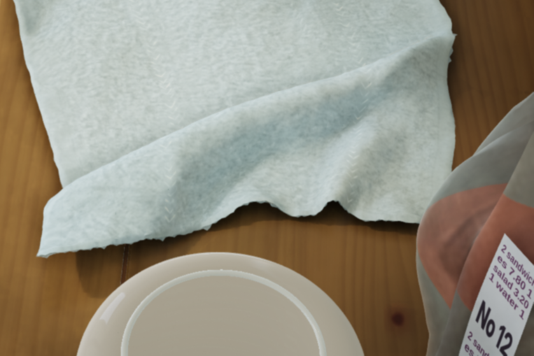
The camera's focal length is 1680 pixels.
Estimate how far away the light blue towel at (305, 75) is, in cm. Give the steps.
Actual size ~ 20.8 cm
Opposite edges: (38, 105), (450, 59)
Size in pixels = sqrt((450 - 38)**2 + (105 - 59)**2) = 415 px
Depth = focal length * actual size / size in pixels = 1680 * 20.8 / 415 = 84.2 cm
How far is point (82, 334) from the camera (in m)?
0.747
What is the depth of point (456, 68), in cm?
86.1
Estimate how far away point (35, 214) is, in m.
0.788
